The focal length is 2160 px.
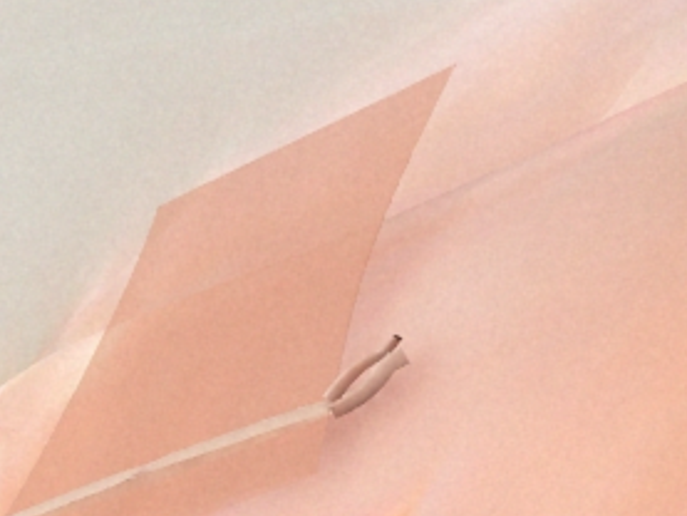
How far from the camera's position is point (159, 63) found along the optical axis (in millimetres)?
504

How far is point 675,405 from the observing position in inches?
11.72

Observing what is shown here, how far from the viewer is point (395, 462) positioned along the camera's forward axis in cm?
32.7

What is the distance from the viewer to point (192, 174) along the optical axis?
473mm

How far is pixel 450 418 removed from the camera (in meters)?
0.327

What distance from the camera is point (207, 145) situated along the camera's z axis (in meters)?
0.475

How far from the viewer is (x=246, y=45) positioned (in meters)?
0.487

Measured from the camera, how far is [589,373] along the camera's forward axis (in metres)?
0.316

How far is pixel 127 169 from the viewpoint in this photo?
48.8 cm
